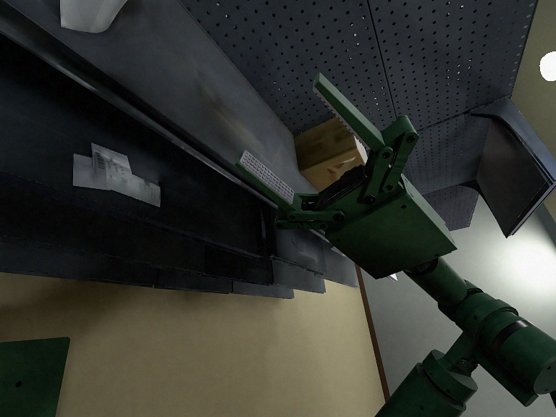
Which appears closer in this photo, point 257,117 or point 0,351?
point 257,117

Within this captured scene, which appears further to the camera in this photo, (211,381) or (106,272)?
(211,381)

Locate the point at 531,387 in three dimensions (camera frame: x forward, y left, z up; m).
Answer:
(0.247, -0.243, -0.171)

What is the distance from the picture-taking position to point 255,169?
9.55 inches

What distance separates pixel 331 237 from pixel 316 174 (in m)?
0.506

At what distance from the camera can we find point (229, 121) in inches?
18.86

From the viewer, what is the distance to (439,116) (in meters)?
0.793

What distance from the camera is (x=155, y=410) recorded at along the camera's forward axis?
1207 millimetres

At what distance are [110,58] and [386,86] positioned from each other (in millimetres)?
625

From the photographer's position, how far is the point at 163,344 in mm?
1334

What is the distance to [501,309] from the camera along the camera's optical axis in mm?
291

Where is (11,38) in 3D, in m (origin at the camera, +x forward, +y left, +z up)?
(0.233, 0.241, 0.154)

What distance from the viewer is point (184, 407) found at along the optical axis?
1.334 m

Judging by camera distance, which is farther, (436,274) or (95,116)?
(95,116)

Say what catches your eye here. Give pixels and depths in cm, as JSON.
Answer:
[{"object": "white papers", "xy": [99, 169], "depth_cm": 53.5}]

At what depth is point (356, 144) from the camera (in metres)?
0.672

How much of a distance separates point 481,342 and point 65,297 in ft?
4.393

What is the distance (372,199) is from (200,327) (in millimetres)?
1621
